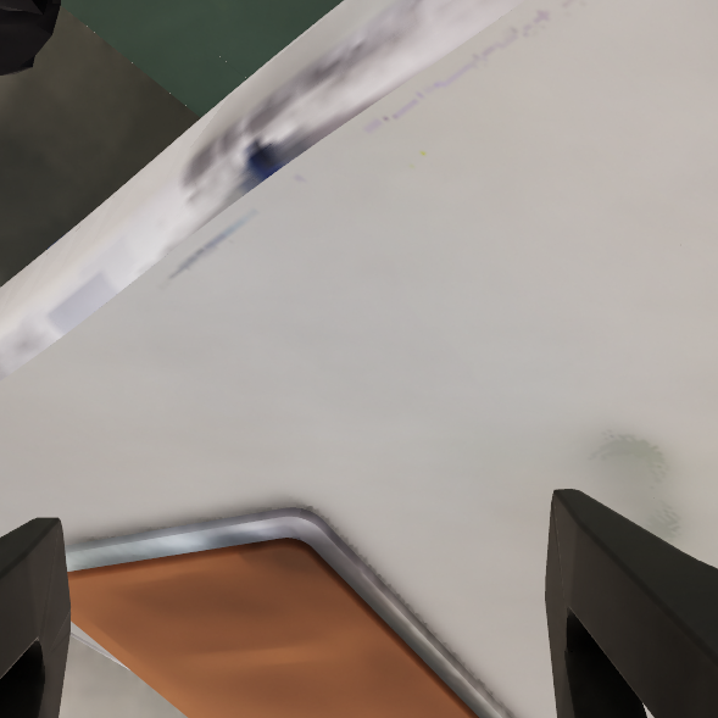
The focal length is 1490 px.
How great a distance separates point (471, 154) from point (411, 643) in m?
0.254

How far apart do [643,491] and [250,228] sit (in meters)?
0.155

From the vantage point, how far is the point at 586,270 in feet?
1.338

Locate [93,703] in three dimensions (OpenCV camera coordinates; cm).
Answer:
(-21.7, 28.2, 121.6)

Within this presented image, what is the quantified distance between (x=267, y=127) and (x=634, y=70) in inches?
4.00

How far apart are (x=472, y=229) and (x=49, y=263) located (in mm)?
164

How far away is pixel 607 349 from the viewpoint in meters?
0.431

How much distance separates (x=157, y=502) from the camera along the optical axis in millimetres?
555

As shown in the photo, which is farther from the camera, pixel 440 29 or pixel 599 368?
pixel 599 368

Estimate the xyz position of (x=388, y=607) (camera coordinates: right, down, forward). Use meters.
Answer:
(0.011, 0.094, 0.563)

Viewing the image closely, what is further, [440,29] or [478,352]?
[478,352]

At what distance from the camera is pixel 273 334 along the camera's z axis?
46.1 centimetres

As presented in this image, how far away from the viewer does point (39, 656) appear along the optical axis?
0.491ft

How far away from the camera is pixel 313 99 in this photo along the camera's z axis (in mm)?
388

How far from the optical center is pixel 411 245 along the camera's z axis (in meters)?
0.416

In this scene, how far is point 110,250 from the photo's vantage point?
0.457 metres

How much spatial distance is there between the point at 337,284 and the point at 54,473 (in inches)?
6.81

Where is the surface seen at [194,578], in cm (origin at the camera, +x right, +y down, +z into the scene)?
(-6.3, 8.4, 57.3)

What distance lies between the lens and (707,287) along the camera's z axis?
0.402m

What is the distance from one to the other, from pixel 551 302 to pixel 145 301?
128mm
